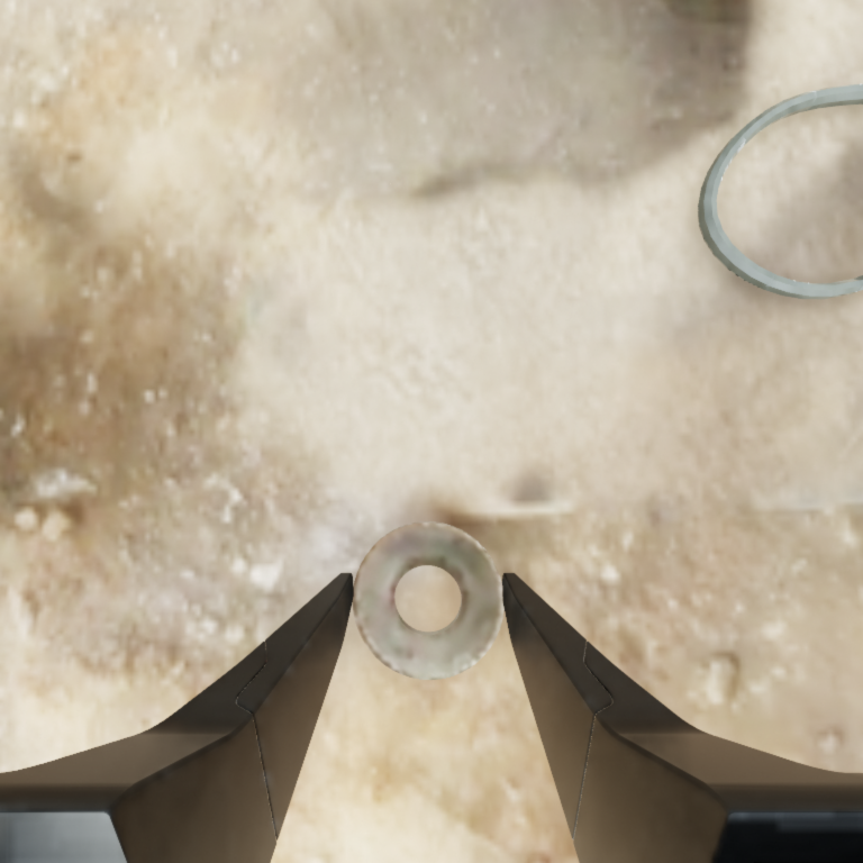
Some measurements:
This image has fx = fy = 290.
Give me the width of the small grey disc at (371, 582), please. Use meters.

Maybe 0.055 meters.

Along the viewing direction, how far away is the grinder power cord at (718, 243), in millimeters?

The depth is 117 millimeters.

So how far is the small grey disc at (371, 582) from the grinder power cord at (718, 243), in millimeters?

Roughly 193 millimeters.

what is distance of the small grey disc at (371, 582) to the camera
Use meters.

0.107 meters or so.

